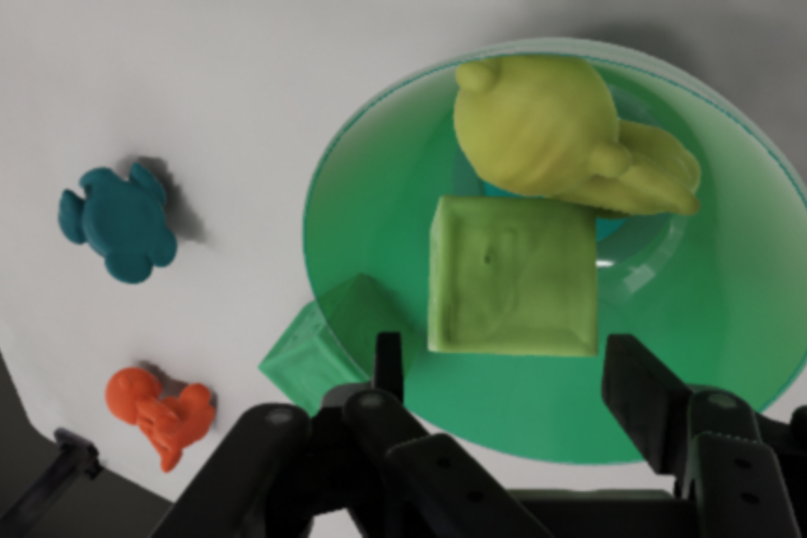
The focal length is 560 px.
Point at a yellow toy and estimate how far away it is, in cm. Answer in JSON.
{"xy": [578, 141], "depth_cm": 14.5}
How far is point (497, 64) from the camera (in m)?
0.15
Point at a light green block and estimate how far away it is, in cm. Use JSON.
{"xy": [512, 297], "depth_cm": 19.0}
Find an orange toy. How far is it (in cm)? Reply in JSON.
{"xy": [122, 391], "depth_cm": 42.1}
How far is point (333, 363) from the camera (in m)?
0.27
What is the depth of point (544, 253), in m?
0.19
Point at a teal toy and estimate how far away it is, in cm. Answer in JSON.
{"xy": [142, 241], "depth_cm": 29.9}
